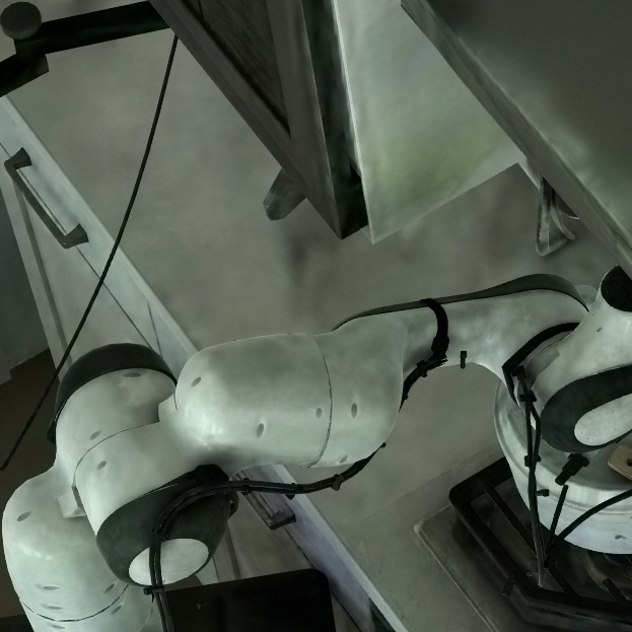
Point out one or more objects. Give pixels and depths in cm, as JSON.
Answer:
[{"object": "hob grate", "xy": [464, 489], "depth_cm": 337.3}]

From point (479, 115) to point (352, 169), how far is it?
121 millimetres

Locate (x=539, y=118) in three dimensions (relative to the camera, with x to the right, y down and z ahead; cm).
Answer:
(17.0, -15.0, 262.0)

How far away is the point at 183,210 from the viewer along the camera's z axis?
3.660m

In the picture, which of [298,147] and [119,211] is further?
[119,211]

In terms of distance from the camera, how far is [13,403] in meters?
4.683

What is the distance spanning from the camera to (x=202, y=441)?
9.279 feet

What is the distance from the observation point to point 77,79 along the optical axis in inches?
148.68

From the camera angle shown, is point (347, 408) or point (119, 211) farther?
point (119, 211)

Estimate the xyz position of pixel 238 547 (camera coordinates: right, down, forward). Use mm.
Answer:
(-91, 272, 4043)

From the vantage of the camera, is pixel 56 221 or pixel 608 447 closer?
pixel 608 447

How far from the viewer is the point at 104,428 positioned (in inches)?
112.39

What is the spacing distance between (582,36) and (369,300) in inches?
38.34

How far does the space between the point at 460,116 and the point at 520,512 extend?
0.601 metres

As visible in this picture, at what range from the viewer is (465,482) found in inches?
132.98

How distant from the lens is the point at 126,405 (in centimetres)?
286.3

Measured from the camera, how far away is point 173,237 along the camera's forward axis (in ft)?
11.947

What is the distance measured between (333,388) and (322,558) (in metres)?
0.789
